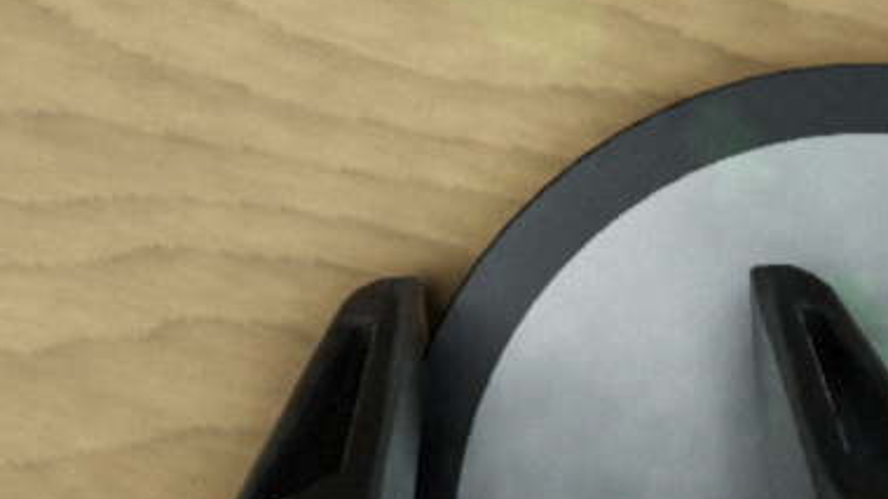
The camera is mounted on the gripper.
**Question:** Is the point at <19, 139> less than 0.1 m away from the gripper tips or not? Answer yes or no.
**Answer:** yes

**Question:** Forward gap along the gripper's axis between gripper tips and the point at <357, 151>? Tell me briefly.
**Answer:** Still 0.009 m.

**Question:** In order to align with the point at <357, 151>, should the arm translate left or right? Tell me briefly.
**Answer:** From what I can see, left.

